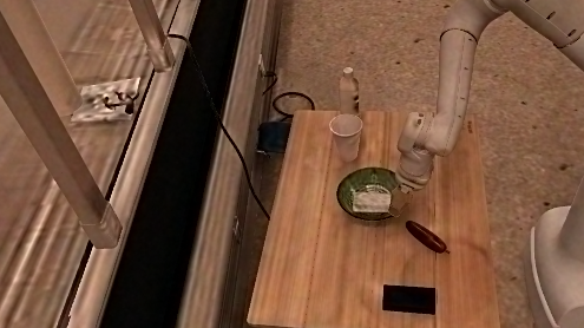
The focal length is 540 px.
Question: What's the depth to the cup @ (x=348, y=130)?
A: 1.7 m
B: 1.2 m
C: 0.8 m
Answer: A

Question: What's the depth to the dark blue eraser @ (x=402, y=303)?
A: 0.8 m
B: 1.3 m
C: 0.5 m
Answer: B

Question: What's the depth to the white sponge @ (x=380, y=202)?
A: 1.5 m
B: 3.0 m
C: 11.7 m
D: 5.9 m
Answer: A

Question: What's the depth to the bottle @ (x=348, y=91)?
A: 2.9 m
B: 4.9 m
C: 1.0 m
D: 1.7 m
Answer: D

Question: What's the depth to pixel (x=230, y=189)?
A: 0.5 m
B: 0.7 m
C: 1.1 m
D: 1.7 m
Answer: D

